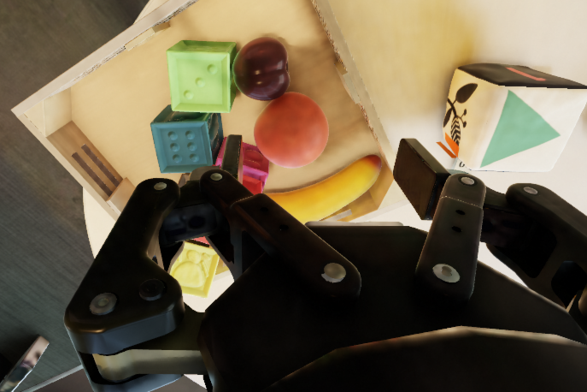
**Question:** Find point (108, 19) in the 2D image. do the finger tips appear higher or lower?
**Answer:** Lower

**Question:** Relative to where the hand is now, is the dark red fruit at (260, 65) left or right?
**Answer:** Left

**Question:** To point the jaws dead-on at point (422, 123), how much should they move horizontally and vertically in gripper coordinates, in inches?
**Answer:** Right by 5.8 inches; down by 2.4 inches

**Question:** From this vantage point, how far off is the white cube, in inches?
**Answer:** 10.8 inches

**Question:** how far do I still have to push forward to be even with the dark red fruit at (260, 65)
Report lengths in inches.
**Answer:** 5.7 inches

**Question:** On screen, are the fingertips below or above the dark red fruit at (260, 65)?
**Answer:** Below

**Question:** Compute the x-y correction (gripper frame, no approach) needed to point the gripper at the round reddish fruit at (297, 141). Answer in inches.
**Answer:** Right by 0.2 inches; down by 2.0 inches

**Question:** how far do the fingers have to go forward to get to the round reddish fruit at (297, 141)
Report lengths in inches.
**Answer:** 4.8 inches

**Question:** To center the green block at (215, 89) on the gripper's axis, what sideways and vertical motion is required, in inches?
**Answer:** Left by 2.7 inches; down by 0.4 inches

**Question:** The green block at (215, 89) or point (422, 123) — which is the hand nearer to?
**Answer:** The green block at (215, 89)

